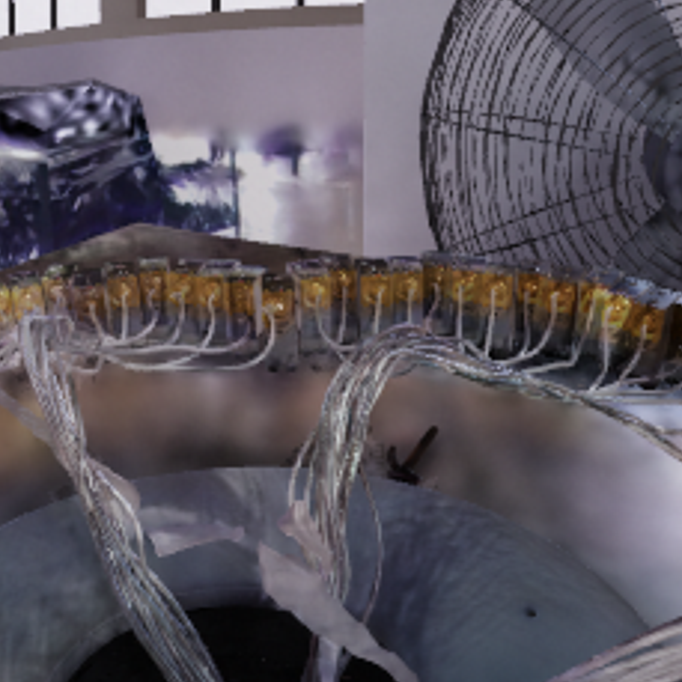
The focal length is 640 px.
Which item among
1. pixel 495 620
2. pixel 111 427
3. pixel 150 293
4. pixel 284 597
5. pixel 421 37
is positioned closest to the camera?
pixel 284 597

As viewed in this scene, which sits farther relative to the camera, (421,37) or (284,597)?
(421,37)

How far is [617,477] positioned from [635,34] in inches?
19.10

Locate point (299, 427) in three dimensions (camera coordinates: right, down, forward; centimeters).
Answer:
(-2.5, 5.3, 38.5)

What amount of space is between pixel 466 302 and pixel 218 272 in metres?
0.180

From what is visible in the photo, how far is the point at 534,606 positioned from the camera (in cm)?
23.4

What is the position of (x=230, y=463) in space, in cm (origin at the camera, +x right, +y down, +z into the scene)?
(-6.1, 7.0, 35.1)

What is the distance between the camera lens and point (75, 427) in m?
0.218

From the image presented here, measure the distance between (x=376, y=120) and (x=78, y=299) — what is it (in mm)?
781

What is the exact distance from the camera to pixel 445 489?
0.327m

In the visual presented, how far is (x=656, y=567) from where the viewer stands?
0.847 feet

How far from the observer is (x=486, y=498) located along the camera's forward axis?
31.8 centimetres

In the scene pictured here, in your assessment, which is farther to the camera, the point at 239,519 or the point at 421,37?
the point at 421,37

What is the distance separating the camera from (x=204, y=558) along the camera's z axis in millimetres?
264

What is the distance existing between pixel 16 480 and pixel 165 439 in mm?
92

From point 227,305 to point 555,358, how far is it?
24.0cm

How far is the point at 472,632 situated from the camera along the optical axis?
225 mm

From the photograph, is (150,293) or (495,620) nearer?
(495,620)

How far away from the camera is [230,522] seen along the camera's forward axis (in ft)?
0.941

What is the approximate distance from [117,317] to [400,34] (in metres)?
0.780

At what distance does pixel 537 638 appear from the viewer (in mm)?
219

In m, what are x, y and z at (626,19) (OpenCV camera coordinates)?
(0.304, -0.326, 0.557)

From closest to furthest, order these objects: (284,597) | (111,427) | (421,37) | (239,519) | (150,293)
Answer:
(284,597) → (239,519) → (111,427) → (150,293) → (421,37)
